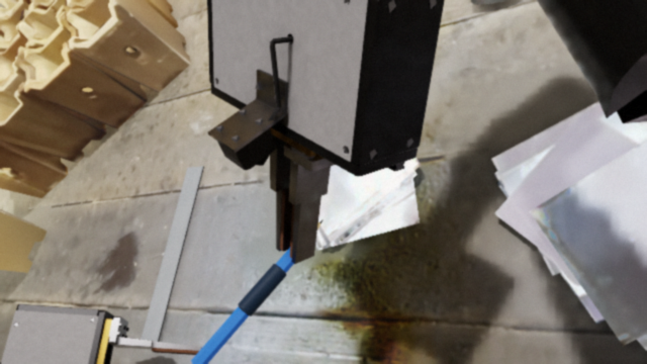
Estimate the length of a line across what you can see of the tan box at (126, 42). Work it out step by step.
Physical span ≈ 11.4 cm
Opposite edges: (112, 70), (146, 3)
Apparent span = √((146 − 112)² + (70 − 3)²) = 75 px
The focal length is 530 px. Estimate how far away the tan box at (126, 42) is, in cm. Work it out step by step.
Distance = focal length × physical span / apparent span = 530 × 11.4 / 75 = 80.6 cm
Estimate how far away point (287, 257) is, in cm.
35.0
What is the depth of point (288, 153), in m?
0.297
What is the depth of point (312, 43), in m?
0.252
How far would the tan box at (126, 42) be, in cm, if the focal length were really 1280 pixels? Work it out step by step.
Distance = focal length × physical span / apparent span = 1280 × 11.4 / 75 = 194.6 cm
